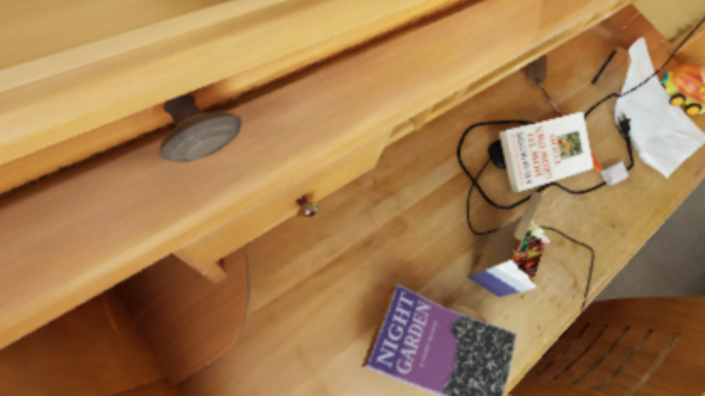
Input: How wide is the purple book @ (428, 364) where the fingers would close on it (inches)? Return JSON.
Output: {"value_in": 3.9}
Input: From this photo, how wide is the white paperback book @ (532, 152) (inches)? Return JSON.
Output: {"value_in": 4.1}
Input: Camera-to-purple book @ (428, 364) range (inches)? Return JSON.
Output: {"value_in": 16.7}
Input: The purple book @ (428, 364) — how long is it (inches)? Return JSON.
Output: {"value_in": 6.9}
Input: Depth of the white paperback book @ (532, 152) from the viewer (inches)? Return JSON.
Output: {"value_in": 24.1}
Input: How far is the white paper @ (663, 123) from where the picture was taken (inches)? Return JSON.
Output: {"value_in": 30.3}
